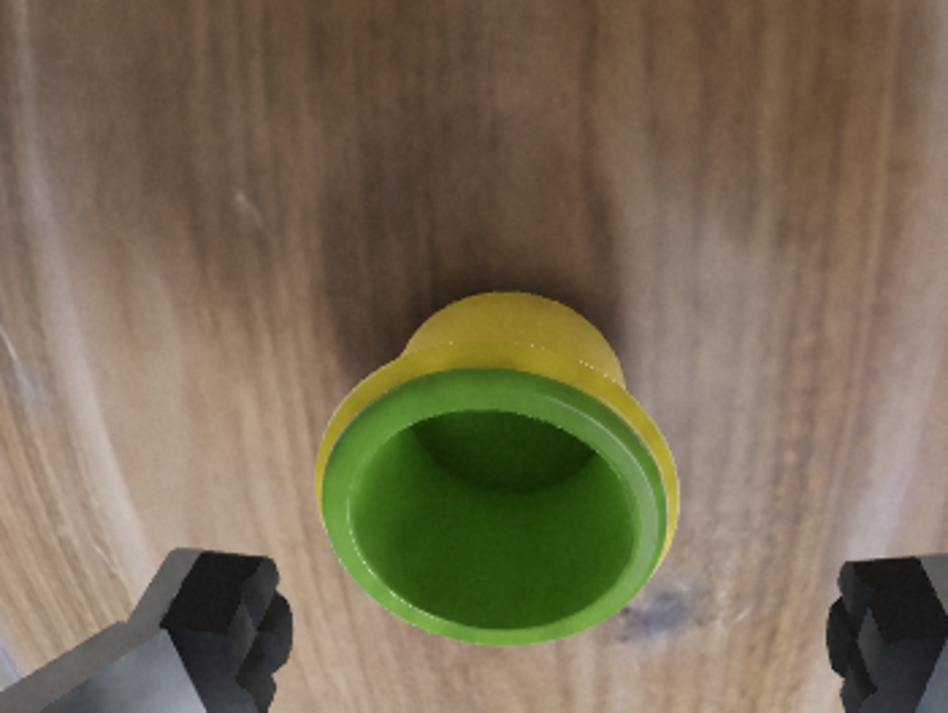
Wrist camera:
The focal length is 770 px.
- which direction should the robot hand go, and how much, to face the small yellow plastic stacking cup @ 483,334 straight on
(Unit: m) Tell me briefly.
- I'd say 0.011 metres to the left and 0.026 metres up.
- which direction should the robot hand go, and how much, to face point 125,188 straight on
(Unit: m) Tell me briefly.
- I'd say 0.081 metres to the left and 0.047 metres up.
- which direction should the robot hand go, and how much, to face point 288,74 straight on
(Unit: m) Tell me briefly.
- I'd say 0.045 metres to the left and 0.064 metres up.
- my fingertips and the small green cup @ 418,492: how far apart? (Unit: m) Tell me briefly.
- That's about 0.043 metres.
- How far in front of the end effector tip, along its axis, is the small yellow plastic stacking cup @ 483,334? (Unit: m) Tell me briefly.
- Approx. 0.028 metres.
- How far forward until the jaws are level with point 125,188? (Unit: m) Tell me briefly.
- Still 0.048 metres.
